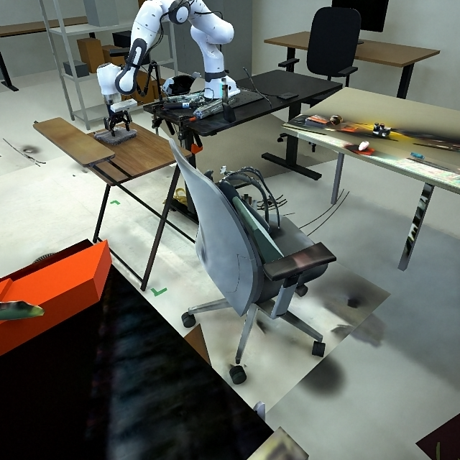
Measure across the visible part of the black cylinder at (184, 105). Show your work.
True span ≈ 25.0 cm
Edges: (163, 106), (206, 104)
Span in the image = √((206 - 163)² + (106 - 104)²) = 43 px
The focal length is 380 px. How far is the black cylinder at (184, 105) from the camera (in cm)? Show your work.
Depth = focal length · true span / span in the image = 380 · 25.0 / 43 = 220.9 cm
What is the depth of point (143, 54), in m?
1.75
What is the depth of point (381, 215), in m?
2.67
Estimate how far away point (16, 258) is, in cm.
238.2
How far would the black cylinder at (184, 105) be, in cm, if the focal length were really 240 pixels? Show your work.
Depth = focal length · true span / span in the image = 240 · 25.0 / 43 = 139.5 cm
